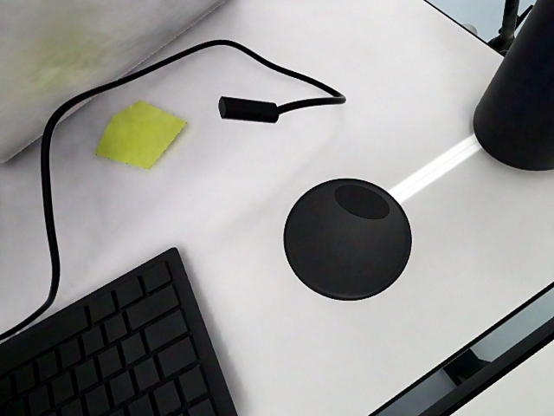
Question: Do you know how wide the black round disc is? Use cm. Answer in a sentence.
Answer: From the image, the width of the black round disc is estimated at 9.0 cm.

Question: If I drew a straight line from the black round disc @ 346,254 to the sticky note @ 122,139, how long would it be? Use cm. Answer in a sentence.
Answer: Measured in 3D, the distance from the black round disc @ 346,254 to the sticky note @ 122,139 is 23.2 cm.

